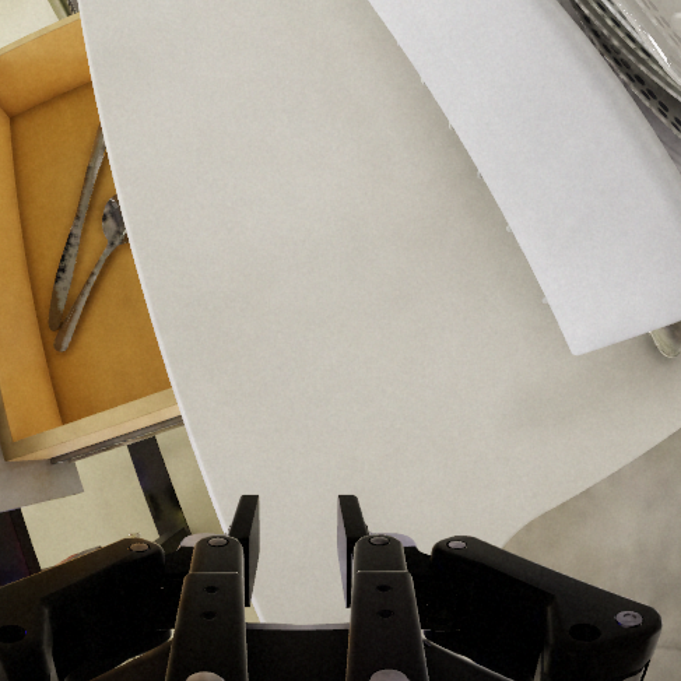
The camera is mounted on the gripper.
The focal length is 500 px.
What's the depth of the spoon located at (119,234) in this frame in centimeters? Use a full sentence. From the viewpoint of this photo, the spoon located at (119,234) is 41.9 centimetres away.
Find the depth of the table knife located at (74,239). I need it in centimeters. Use a full sentence. The camera depth at the table knife located at (74,239) is 41.3 centimetres.
does the spot at (575,318) exceed 8.8 centimetres in distance from the camera
True or false? True.
